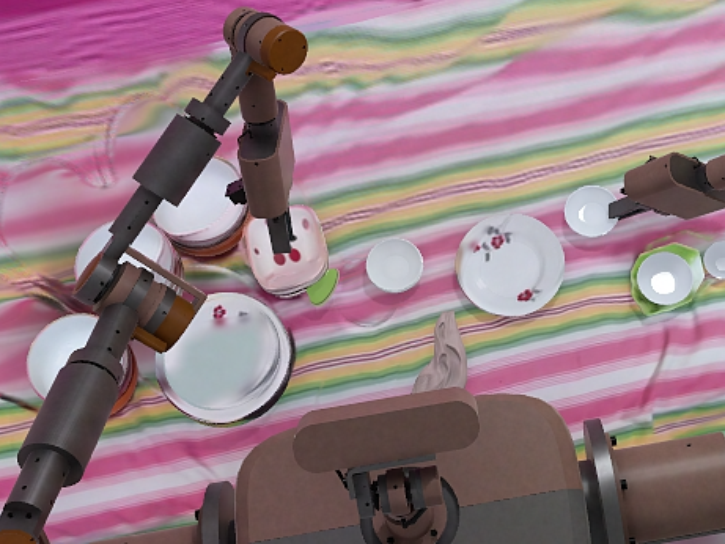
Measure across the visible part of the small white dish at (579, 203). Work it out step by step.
Real size ≈ 7.6 cm
Edges: (591, 185), (591, 237)
Apparent size = 237 - 185 = 52 px
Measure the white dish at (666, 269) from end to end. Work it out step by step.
Real size ≈ 7.9 cm
Edges: (637, 278), (693, 278)
Apparent size = 693 - 637 = 56 px
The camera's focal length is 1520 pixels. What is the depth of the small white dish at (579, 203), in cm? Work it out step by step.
Depth = focal length * real size / apparent size = 1520 * 7.6 / 52 = 222.2 cm
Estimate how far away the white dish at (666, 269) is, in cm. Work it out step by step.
Depth = focal length * real size / apparent size = 1520 * 7.9 / 56 = 214.4 cm
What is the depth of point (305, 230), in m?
2.116
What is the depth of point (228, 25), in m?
1.729
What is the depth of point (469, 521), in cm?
138.7
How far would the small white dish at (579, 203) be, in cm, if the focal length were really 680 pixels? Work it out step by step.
Depth = focal length * real size / apparent size = 680 * 7.6 / 52 = 99.4 cm
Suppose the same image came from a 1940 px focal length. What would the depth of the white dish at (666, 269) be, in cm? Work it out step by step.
Depth = focal length * real size / apparent size = 1940 * 7.9 / 56 = 273.7 cm
